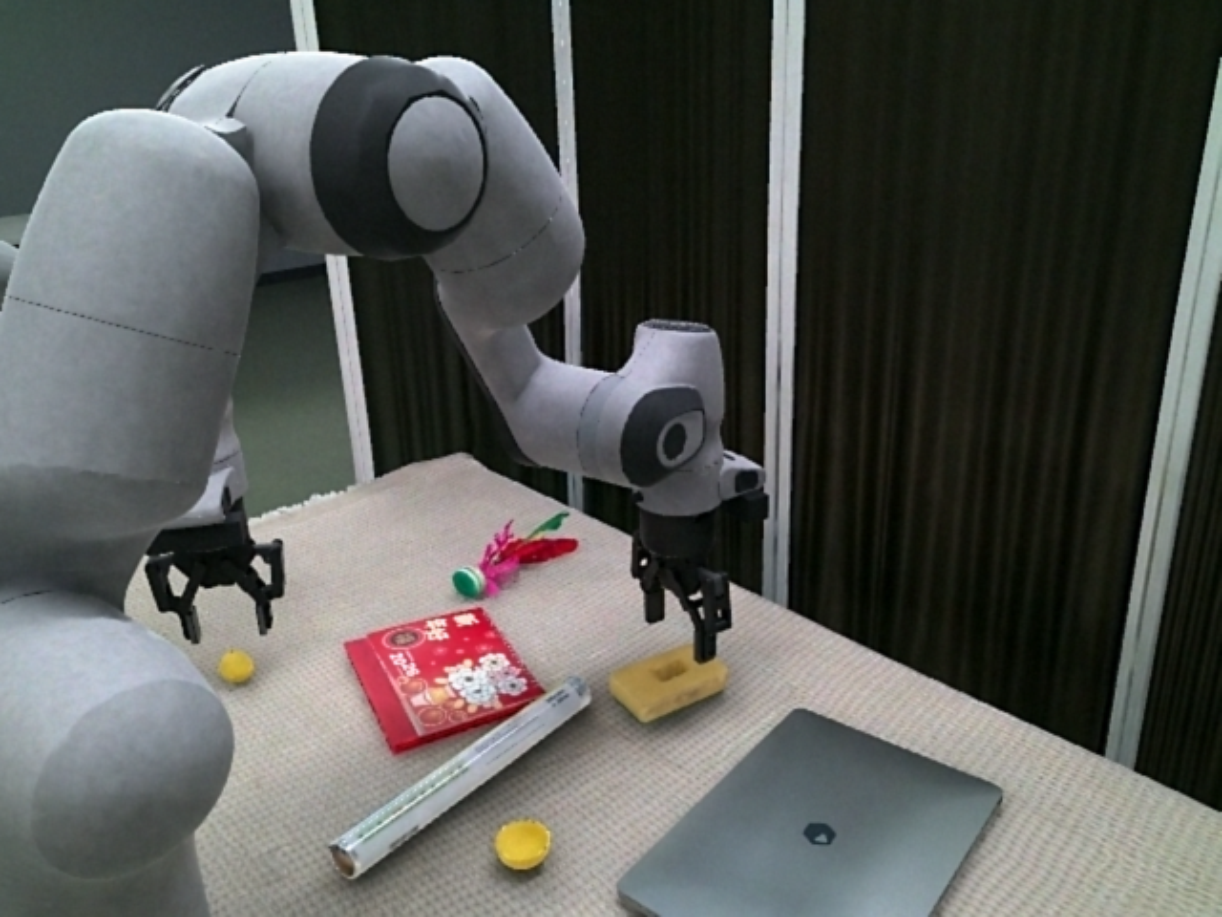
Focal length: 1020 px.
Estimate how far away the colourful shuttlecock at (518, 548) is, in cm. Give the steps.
True span ≈ 15.5 cm
Opposite edges: (454, 584), (559, 526)
Apparent span = √((559 - 454)² + (584 - 526)²) = 120 px
Distance from the camera = focal length × true span / apparent span = 1020 × 15.5 / 120 = 131.8 cm
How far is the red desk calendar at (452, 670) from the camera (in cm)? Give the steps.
True span ≈ 16.8 cm
Opposite edges: (368, 699), (515, 650)
Apparent span = √((515 - 368)² + (699 - 650)²) = 155 px
Distance from the camera = focal length × true span / apparent span = 1020 × 16.8 / 155 = 110.6 cm
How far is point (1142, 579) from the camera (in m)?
1.284
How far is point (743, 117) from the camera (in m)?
1.406
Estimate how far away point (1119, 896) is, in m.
0.808
